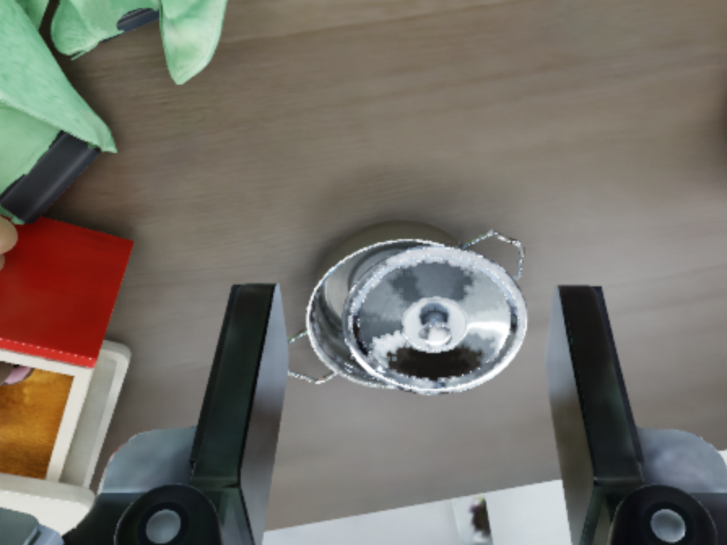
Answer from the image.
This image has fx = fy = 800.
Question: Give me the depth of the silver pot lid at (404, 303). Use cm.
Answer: about 41.6 centimetres

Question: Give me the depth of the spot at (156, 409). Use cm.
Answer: about 48.8 centimetres

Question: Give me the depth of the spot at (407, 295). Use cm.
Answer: about 41.3 centimetres

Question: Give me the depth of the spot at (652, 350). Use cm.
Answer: about 49.0 centimetres

